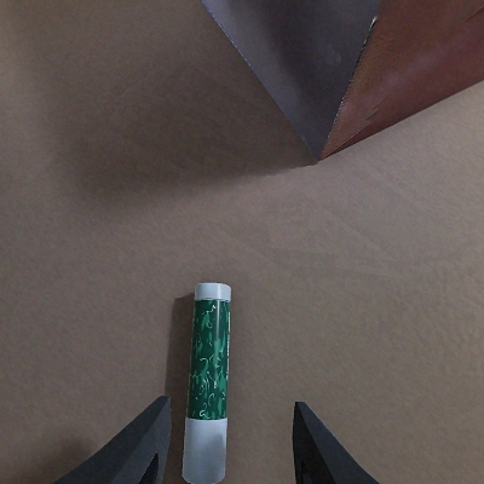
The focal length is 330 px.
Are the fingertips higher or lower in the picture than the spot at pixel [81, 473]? higher
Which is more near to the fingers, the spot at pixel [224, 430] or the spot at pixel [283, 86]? the spot at pixel [224, 430]
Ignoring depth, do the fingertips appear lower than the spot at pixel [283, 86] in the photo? yes
